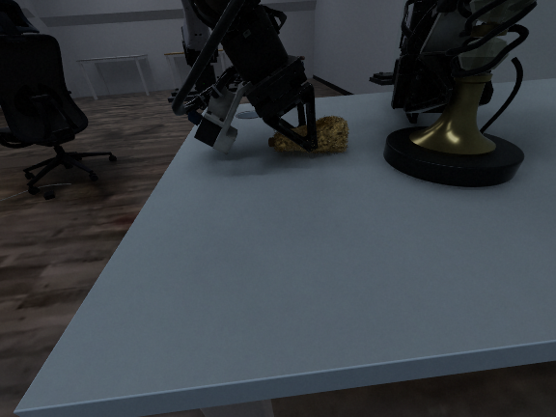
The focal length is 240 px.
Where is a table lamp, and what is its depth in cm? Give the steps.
Pixel: (474, 151)
Edge pixels: (451, 186), (466, 7)
Size in pixels = √((466 - 451)² + (186 - 7)²) = 180 px
Physical size ≈ 16.7 cm
Distance = focal length × physical size / size in pixels = 240 × 16.7 / 180 = 22.3 cm
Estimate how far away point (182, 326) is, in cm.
13.6
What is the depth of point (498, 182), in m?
0.232
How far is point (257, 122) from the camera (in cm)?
46.7
